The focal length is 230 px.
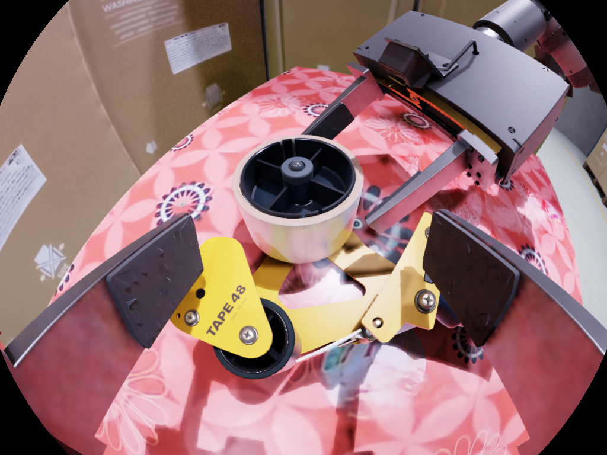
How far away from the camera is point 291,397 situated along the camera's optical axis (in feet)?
0.372

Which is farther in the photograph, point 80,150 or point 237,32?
point 237,32

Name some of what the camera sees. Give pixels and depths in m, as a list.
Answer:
- beige tape roll (339, 223): 0.130 m

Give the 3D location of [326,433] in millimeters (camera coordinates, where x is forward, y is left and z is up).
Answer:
(98, -14, -129)

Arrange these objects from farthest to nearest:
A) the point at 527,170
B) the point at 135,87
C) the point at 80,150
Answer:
the point at 135,87
the point at 80,150
the point at 527,170

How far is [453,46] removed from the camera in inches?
3.83

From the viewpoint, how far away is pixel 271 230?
0.412 ft

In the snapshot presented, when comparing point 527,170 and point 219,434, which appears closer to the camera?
point 219,434

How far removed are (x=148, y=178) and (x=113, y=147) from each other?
30.3 centimetres

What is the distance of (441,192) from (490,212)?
0.230 feet

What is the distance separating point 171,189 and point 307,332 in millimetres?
197

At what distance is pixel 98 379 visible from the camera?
0.026 metres

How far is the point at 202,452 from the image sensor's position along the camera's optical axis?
3.33 inches

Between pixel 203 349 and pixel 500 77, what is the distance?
26.2 cm

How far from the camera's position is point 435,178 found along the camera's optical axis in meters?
0.110

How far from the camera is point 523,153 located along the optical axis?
0.260 feet

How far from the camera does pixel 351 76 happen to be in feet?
1.316

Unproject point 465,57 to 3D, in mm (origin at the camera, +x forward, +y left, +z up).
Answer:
(92, -108, 114)
